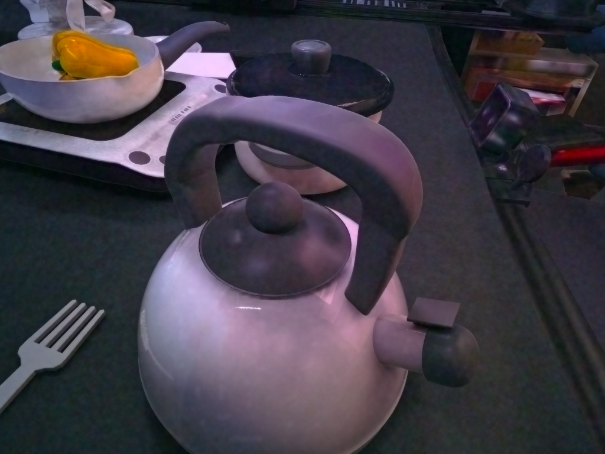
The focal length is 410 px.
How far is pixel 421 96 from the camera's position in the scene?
448 millimetres

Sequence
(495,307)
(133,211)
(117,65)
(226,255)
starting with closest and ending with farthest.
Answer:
(226,255)
(495,307)
(133,211)
(117,65)

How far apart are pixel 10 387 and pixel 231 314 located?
11.6 centimetres

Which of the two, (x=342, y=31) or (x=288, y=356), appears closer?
(x=288, y=356)

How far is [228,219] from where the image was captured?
15.5cm

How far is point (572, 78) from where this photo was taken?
978 mm

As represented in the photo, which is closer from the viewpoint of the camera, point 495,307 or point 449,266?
point 495,307

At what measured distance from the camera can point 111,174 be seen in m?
0.270

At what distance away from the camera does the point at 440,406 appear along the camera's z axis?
0.597 ft

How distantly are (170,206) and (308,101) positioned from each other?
18.6cm

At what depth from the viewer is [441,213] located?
0.949 ft

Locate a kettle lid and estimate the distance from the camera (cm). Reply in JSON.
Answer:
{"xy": [309, 237], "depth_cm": 14.7}

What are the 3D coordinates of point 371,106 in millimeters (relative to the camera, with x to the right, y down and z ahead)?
(44, -76, 260)

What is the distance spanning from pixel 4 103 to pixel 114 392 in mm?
261

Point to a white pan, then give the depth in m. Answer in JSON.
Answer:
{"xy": [86, 99], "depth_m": 0.269}

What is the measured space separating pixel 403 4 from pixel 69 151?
29.03 inches

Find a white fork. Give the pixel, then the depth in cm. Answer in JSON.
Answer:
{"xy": [42, 358], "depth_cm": 18.7}

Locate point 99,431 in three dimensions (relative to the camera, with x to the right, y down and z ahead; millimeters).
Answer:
(-83, 83, 168)

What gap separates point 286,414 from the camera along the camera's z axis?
0.437 feet

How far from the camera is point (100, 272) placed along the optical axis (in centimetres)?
23.3
